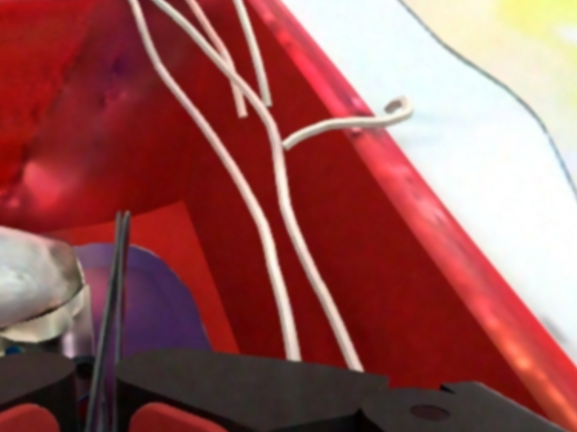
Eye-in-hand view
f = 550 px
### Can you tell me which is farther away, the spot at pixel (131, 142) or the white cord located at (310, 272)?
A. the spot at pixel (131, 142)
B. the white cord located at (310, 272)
A

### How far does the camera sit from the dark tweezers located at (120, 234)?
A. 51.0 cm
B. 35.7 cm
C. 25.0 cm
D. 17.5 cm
D

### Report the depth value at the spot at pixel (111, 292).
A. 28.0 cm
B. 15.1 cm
B

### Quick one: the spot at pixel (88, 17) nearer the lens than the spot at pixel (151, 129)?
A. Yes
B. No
A

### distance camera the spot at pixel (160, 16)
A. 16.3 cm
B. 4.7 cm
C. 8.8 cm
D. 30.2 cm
D

